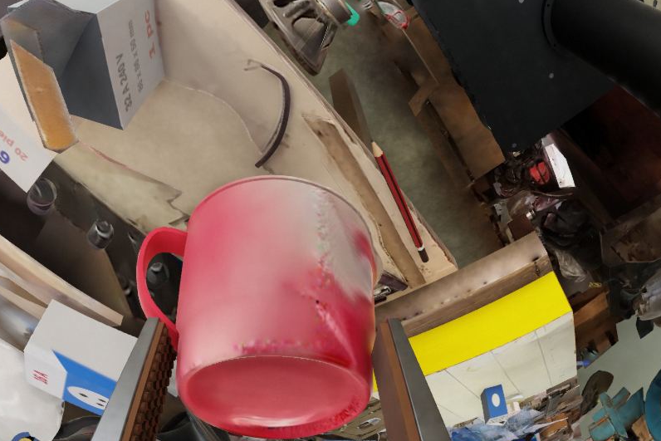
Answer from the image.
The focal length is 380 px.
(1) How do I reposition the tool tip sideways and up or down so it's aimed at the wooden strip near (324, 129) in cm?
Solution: 3.5 cm right and 2.2 cm up, roughly.
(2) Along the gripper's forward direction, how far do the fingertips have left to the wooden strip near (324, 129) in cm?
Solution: Roughly 16.4 cm.
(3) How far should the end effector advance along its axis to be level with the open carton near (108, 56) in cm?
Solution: 8.0 cm.
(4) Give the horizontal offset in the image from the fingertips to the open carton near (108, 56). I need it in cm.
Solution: Something like 8.5 cm left.
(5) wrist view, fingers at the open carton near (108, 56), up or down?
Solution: Head up to aim at the open carton near (108, 56).
